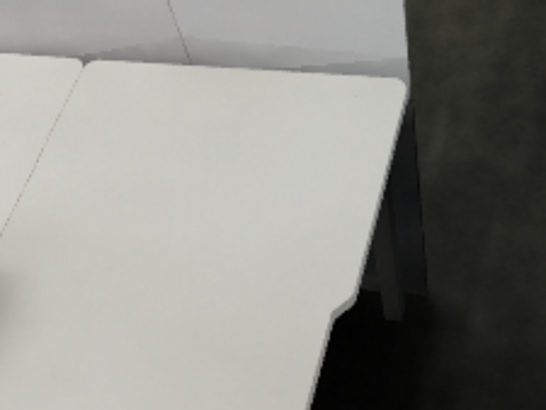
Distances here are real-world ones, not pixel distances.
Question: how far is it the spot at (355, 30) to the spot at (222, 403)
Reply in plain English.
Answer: I get 0.62 m.

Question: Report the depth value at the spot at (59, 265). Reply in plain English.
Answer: Around 1.39 m.

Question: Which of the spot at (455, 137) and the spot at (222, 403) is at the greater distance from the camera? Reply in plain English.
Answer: The spot at (455, 137) is farther.

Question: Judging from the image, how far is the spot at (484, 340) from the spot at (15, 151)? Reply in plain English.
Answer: I get 1.09 m.

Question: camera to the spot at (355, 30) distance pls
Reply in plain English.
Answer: I'd estimate 1.43 m.

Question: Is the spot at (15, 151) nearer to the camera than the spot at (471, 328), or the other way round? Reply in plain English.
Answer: The spot at (15, 151) is nearer the lens.

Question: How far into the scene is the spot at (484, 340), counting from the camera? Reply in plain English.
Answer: 1.99 m from the camera.

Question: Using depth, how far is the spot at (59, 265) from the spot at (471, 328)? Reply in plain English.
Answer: About 1.02 m, straight-line.

